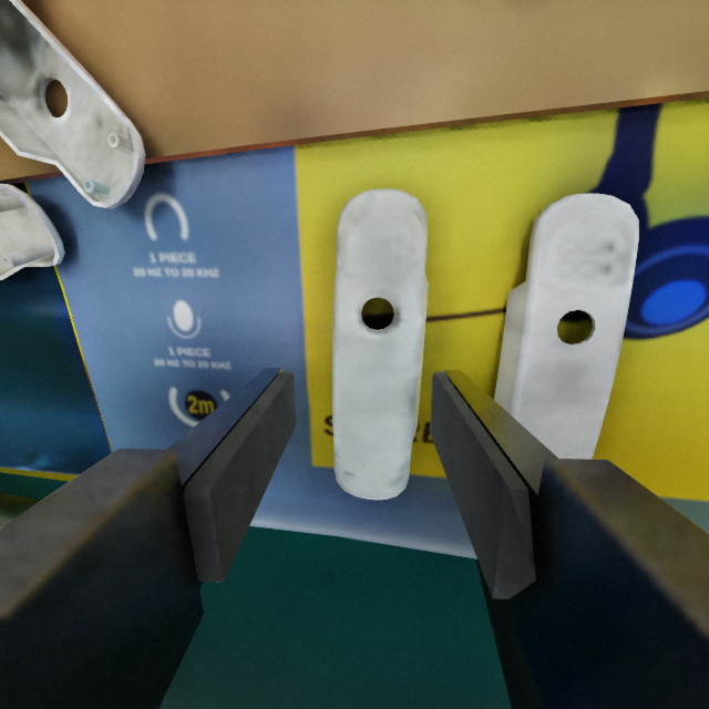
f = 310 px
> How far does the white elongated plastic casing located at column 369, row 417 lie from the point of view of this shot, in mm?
around 91 mm
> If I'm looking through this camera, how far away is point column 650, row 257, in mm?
around 82 mm
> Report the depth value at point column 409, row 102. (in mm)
around 74 mm
